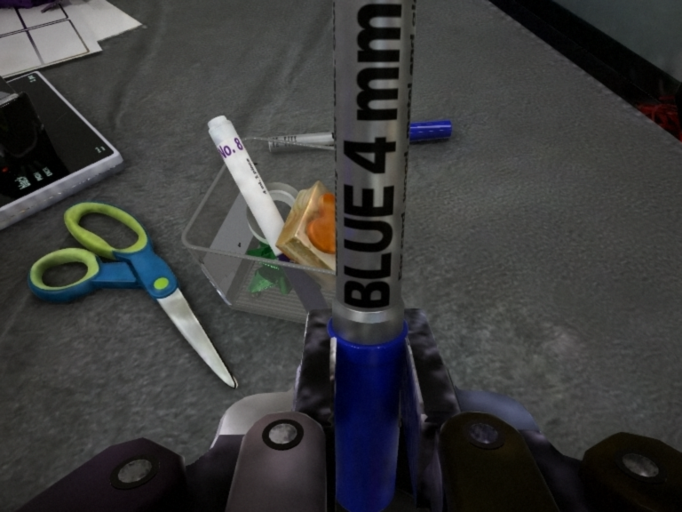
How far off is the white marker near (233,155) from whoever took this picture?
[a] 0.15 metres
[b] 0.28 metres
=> [b]
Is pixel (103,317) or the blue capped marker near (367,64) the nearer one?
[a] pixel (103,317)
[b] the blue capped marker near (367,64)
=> [b]
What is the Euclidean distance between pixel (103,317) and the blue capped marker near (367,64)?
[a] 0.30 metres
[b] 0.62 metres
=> [a]
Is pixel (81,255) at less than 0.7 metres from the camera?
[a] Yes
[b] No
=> [a]
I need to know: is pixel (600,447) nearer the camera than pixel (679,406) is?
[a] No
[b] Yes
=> [b]
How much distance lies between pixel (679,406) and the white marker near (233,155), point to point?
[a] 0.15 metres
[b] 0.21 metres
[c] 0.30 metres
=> [c]
